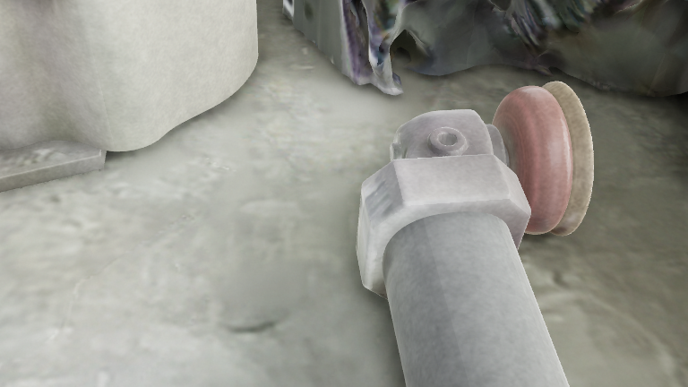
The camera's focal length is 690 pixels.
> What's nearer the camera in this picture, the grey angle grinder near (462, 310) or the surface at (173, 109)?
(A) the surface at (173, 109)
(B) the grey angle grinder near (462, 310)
B
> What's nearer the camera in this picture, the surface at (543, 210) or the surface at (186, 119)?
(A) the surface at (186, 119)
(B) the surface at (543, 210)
B
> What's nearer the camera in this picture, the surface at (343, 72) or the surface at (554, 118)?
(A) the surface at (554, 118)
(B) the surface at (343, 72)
A
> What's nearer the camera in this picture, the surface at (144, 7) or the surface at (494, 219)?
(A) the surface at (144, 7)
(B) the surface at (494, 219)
B
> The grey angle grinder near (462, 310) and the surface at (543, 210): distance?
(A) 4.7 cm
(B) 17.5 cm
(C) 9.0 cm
C
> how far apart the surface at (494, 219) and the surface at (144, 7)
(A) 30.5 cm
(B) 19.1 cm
B
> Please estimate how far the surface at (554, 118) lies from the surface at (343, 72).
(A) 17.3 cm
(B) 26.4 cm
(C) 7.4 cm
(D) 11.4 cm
A
